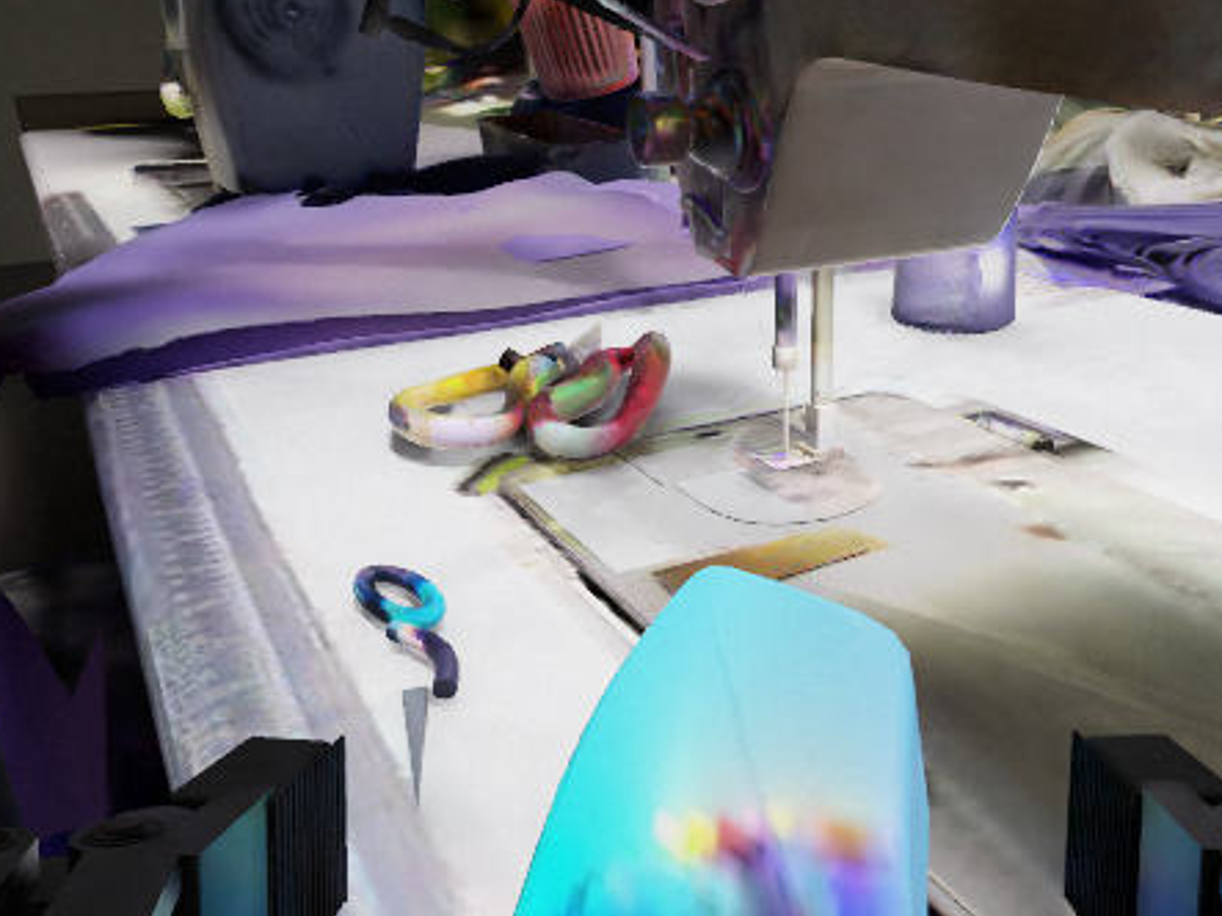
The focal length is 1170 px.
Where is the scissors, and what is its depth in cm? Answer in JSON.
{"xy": [649, 360], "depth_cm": 45.2}
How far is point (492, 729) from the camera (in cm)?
26.5
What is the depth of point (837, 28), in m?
0.258
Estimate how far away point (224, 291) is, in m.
0.570
